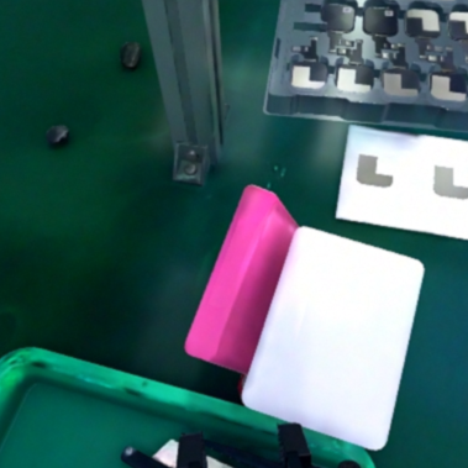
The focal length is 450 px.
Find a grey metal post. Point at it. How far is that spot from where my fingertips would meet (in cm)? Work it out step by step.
Where the fingertips would meet: pixel (241, 440), depth: about 17.3 cm
Grey metal post: pixel (204, 119), depth: about 38.4 cm
Forward = object depth - fingertip depth = 38.4 - 17.3 = 21.1 cm
Right of the fingertips: about -3.1 cm
Down from the fingertips: about -20.3 cm
Straight-line distance = sqrt(forward^2 + right^2 + down^2) = sqrt(21.1^2 + (-3.1)^2 + (-20.3)^2) = 29.4 cm
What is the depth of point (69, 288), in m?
0.381
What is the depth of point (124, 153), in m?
0.442
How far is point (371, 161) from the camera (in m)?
0.427
